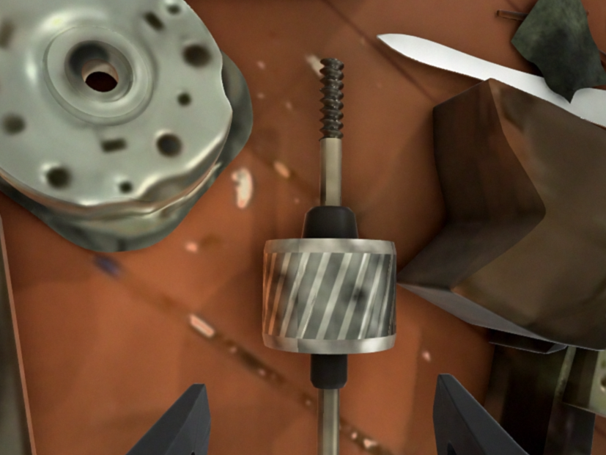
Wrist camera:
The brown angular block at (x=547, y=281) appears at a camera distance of 153 mm.
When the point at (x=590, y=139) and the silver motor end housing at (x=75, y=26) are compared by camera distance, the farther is the point at (x=590, y=139).
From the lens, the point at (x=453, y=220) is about 201 mm away.
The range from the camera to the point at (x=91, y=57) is 146 mm.
